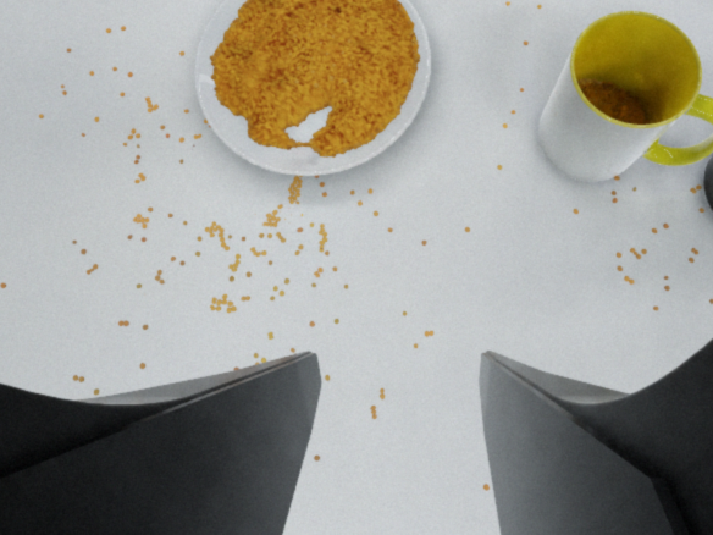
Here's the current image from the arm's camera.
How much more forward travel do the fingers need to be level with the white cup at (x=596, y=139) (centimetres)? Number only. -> 22.5
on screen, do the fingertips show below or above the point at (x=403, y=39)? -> below
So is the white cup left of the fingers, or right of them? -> right
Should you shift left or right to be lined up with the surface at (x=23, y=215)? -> left
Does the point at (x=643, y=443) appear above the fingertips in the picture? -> no
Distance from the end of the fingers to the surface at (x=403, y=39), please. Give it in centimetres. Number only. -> 34.6
